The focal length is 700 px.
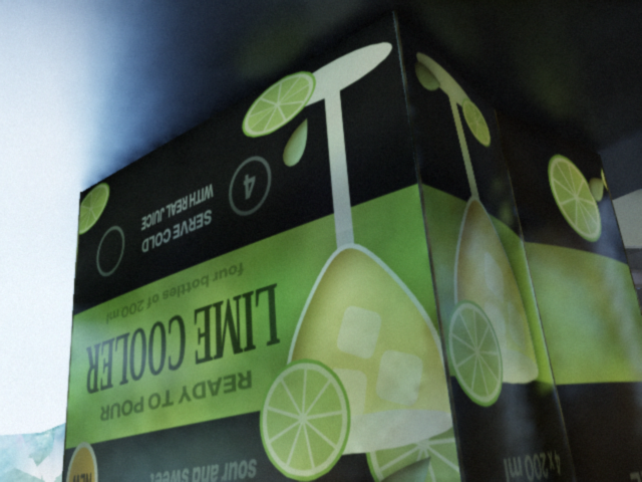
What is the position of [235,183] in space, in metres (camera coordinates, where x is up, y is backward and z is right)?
(0.012, -0.151, -0.018)

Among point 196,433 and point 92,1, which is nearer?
point 92,1

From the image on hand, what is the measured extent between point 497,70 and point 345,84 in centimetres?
4.2

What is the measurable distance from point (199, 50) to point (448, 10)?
49mm

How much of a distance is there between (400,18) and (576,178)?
84 millimetres

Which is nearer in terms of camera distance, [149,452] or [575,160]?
[149,452]

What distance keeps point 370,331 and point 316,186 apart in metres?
0.031

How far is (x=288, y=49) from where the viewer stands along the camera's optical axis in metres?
0.142

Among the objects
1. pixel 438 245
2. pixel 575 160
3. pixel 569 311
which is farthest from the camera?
pixel 575 160

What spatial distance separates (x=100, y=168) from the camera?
0.601 feet

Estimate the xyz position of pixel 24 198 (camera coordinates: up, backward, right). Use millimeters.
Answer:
(12, -196, -83)

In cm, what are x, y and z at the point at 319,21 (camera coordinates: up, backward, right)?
(4.2, -13.4, 0.0)

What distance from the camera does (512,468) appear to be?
0.391ft

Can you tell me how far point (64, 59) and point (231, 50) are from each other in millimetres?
32

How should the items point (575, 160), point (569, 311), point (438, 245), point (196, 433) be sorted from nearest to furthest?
point (438, 245), point (196, 433), point (569, 311), point (575, 160)

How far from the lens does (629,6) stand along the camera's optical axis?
0.141 m

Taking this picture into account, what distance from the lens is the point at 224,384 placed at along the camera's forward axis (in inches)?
5.50

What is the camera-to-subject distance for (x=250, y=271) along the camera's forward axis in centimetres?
14.2

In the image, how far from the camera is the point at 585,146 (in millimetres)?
206

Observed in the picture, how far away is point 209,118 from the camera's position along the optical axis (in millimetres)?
163

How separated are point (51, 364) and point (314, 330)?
1.167ft

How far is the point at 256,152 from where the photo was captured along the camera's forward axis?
0.489ft

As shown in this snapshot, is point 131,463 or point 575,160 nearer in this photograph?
point 131,463
